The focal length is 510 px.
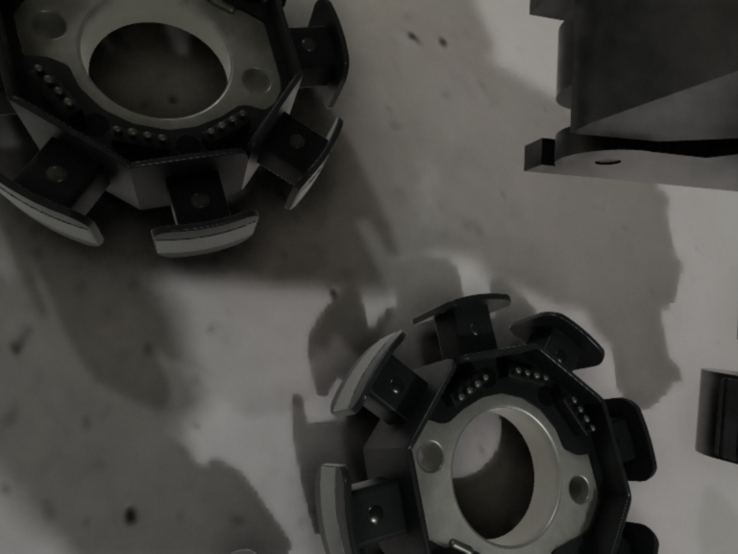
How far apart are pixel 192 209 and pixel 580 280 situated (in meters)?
0.121

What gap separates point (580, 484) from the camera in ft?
0.413

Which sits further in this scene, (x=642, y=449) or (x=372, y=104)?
(x=372, y=104)

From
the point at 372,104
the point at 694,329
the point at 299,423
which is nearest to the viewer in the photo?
the point at 299,423

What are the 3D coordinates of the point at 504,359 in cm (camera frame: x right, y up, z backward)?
(3.4, -2.0, -12.5)

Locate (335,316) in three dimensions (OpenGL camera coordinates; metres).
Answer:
(-0.008, -0.010, -0.133)

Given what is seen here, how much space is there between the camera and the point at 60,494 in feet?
0.344

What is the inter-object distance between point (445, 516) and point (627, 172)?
0.079m

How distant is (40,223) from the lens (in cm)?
11.6

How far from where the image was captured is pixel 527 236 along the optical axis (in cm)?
16.1

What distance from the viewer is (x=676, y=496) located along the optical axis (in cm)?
15.5

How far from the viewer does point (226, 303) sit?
0.410ft

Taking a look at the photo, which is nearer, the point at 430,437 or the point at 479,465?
the point at 430,437

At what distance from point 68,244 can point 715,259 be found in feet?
0.697

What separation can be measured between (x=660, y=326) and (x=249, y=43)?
0.509ft

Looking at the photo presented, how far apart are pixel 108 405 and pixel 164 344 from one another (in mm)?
16

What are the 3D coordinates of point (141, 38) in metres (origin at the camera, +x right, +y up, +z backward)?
(-0.058, 0.061, -0.135)

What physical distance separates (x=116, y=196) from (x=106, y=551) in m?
0.075

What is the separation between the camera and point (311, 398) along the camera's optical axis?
0.413 ft

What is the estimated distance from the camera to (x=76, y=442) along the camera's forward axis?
0.108 m

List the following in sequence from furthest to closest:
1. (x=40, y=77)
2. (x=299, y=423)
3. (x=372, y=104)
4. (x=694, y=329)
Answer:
(x=694, y=329) > (x=372, y=104) > (x=299, y=423) > (x=40, y=77)

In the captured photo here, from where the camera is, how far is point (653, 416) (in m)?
0.160
